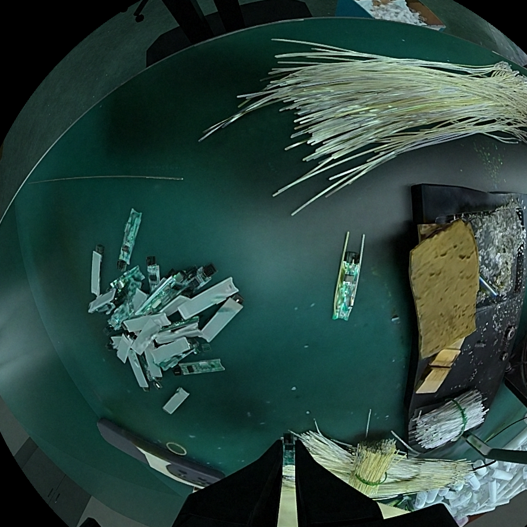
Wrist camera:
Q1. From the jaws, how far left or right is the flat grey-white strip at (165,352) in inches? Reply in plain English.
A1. About 2.9 in left.

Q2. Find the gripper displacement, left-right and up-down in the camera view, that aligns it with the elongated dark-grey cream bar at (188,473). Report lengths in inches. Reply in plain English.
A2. Move the gripper 4.3 in left and 4.1 in down.

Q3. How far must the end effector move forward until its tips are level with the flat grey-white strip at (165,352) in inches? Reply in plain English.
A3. It's 0.4 in.

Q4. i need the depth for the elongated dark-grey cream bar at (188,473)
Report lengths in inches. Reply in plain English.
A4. 6.5 in from the camera.

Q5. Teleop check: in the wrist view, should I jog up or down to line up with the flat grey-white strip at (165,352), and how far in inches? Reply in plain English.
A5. Go 2.0 in up.

